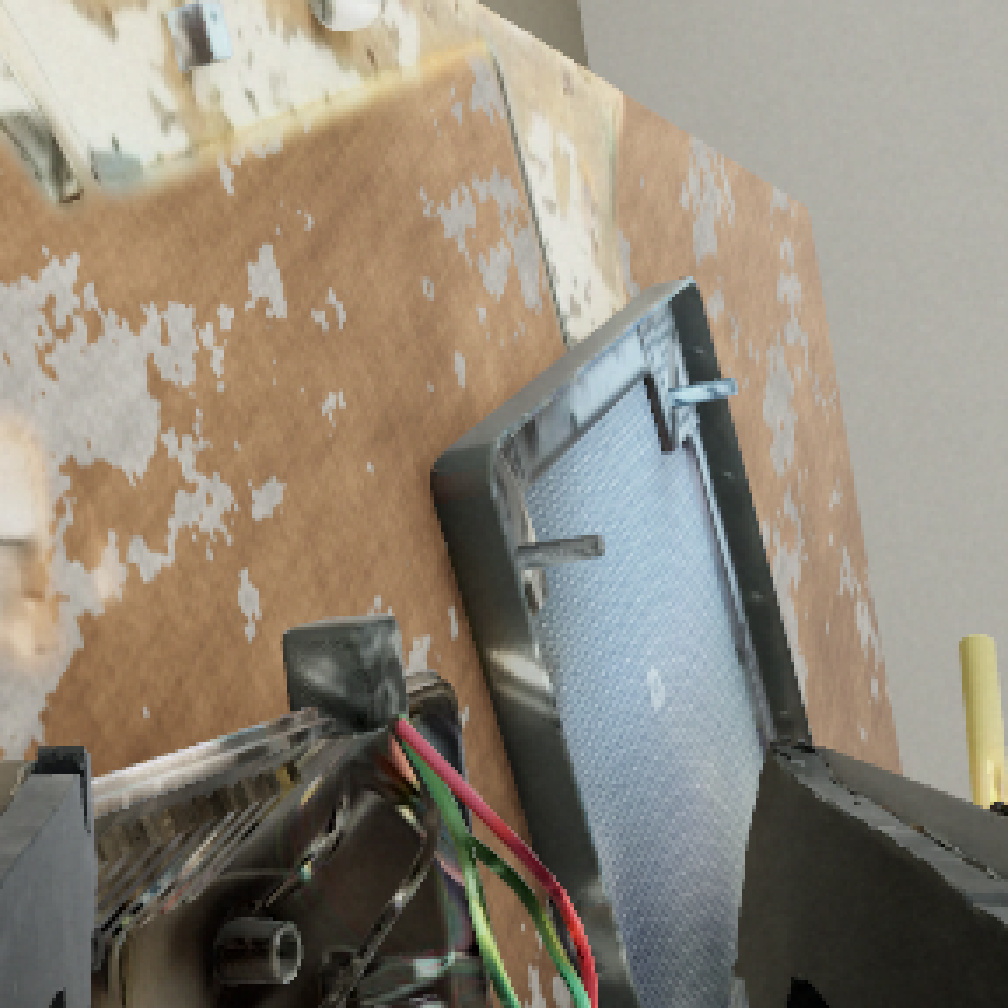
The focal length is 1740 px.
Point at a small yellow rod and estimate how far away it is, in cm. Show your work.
Location: (978, 743)
Edge pixels: (976, 633), (990, 801)
Size in pixels = √((990 − 976)² + (801 − 633)²) = 169 px
Actual size ≈ 3.8 cm
Distance = focal length × actual size ÷ size in pixels = 1740 × 3.8 ÷ 169 = 39.1 cm
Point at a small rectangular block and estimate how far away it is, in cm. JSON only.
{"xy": [201, 19], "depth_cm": 43.6}
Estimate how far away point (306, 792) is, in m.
0.372
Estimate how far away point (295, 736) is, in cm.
32.5
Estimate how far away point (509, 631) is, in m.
0.530
